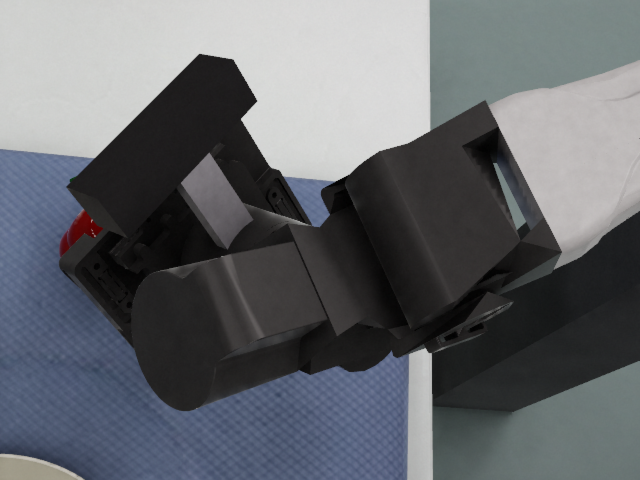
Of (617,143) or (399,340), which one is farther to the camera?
(399,340)

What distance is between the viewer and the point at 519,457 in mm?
1450

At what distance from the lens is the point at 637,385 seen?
1516 millimetres

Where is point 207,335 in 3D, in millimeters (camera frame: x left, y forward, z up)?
(43, 371, -36)

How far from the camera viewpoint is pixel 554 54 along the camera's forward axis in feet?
5.50

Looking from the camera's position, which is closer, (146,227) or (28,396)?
(146,227)

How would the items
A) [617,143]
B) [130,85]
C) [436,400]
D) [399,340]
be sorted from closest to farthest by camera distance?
[617,143] < [399,340] < [130,85] < [436,400]

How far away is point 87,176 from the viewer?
0.42 m

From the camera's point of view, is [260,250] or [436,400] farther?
[436,400]

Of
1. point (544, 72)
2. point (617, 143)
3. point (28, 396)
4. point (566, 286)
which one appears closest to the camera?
point (617, 143)

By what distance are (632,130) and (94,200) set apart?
0.22 meters

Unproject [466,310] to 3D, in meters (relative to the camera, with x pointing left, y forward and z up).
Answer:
(-0.057, 0.379, -0.027)

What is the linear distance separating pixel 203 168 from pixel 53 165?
0.26m

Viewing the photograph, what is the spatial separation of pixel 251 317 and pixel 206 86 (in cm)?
12.1

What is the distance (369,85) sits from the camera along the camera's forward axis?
77.5cm

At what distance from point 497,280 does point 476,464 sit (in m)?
1.11

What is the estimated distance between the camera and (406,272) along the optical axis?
0.38 metres

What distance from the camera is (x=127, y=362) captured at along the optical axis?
2.071 feet

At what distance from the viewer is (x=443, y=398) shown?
138.1 cm

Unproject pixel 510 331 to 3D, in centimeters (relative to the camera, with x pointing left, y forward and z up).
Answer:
(-21.5, 110.3, -10.3)

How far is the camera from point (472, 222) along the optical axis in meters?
0.37

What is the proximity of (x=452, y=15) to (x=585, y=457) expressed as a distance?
757 millimetres

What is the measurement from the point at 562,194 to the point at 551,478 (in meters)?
1.17
